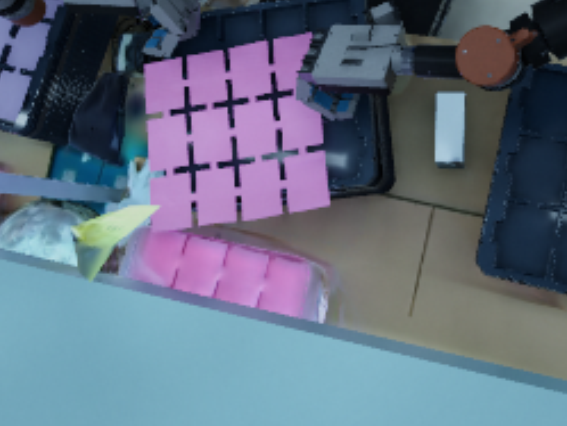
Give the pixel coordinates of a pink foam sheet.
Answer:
(310,185)

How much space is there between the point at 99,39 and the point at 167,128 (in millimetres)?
352

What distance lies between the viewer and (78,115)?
48.62 inches

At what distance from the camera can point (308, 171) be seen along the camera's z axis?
3.052 feet

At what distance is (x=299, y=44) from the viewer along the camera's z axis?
94.4 cm

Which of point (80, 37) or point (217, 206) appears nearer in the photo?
point (217, 206)

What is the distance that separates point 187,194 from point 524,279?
585mm

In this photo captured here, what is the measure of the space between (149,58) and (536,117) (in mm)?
787

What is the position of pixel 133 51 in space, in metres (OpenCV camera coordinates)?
(-0.293, -0.338, 1.192)

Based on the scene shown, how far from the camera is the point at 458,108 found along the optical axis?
3.038ft

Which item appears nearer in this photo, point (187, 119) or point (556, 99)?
point (556, 99)

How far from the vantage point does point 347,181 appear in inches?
35.65

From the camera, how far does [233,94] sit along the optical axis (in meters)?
0.99

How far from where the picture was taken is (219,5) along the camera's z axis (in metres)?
1.51

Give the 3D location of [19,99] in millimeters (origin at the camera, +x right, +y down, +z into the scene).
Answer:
(-490, -229, 1187)

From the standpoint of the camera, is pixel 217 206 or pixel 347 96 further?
pixel 217 206

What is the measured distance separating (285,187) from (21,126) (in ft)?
1.81

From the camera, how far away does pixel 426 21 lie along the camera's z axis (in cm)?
139.9

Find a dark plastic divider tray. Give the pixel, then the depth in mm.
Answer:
(267, 14), 986 mm
